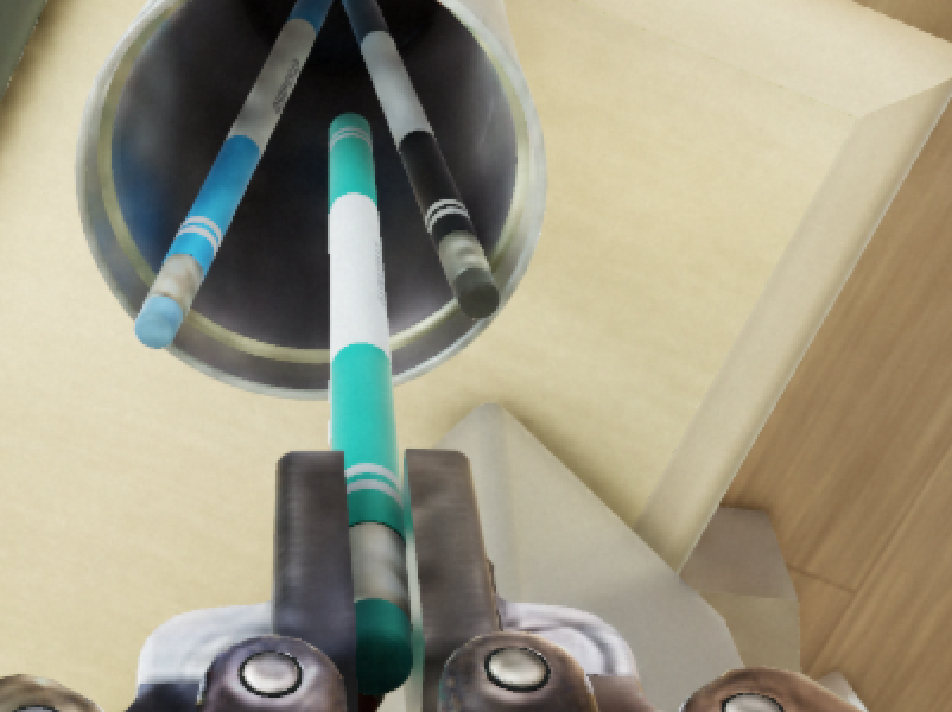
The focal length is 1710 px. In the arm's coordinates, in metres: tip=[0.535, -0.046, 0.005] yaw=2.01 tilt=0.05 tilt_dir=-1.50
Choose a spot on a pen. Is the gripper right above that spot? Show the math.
Pen: pixel (409, 124)
Going straight down, the gripper lands at: (381, 260)
Error right in the image ≈ 0.005 m
Error up in the image ≈ -0.007 m (as if seen from straight overhead; perspective puts the point's pixel above the landing spot)
Image right, in the arm's axes = (cos(yaw), sin(yaw)) = (cos(2.01), sin(2.01)) = (-0.425, 0.905)
Image up, in the arm's axes = (-sin(yaw), cos(yaw)) = (-0.905, -0.425)
Move = error right * image right + error up * image up = 0.005 * (-0.425, 0.905) + (-0.007) * (-0.905, -0.425) = (0.004, 0.007) m
New position = tip + move = (0.535, -0.046) + (0.004, 0.007) = (0.539, -0.039) m
Length of the move = sqrt(0.004^2 + 0.007^2) = 0.008 m
Lined up (within 0.02 m)? 0.008 < 0.02, so yes
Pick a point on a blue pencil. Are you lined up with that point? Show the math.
Blue pencil: pixel (179, 288)
Going straight down, the gripper lands at: (381, 260)
Error right in the image ≈ -0.034 m
Error up in the image ≈ -0.017 m
Image right, in the arm's axes = (cos(yaw), sin(yaw)) = (cos(2.01), sin(2.01)) = (-0.425, 0.905)
Image up, in the arm's axes = (-sin(yaw), cos(yaw)) = (-0.905, -0.425)
Move = error right * image right + error up * image up = -0.034 * (-0.425, 0.905) + (-0.017) * (-0.905, -0.425) = (0.030, -0.024) m
New position = tip + move = (0.535, -0.046) + (0.030, -0.024) = (0.565, -0.070) m
Length of the move = sqrt(0.030^2 + (-0.024)^2) = 0.038 m
Lined up (within 0.02 m)? 0.038 >= 0.02, so no
